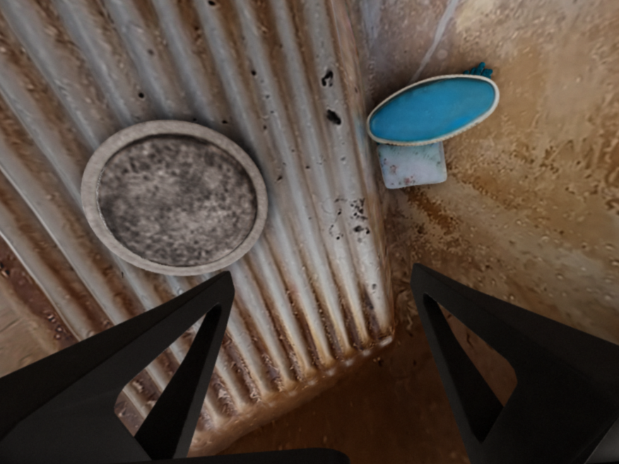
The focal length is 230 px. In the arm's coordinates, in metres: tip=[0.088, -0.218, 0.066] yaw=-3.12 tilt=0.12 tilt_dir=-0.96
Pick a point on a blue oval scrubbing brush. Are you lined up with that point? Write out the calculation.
Blue oval scrubbing brush: at (408, 110)
Spot straight below the gripper: (329, 219)
Error right in the image ≈ 0.082 m
Error up in the image ≈ 0.088 m
Image right, in the arm's axes = (cos(yaw), sin(yaw)) = (cos(-3.12), sin(-3.12)) = (-1.000, -0.022)
Image up, in the arm's axes = (-sin(yaw), cos(yaw)) = (0.022, -1.000)
Move = error right × image right + error up × image up = 0.082 × (-1.000, -0.022) + 0.088 × (0.022, -1.000) = (-0.080, -0.090) m
Target = tip + move = (0.088, -0.218) + (-0.080, -0.090) = (0.008, -0.308) m
Distance to move = √((-0.080)² + (-0.090)²) = 0.120 m
Lined up (within 0.02 m)? 0.120 ≥ 0.02, so no
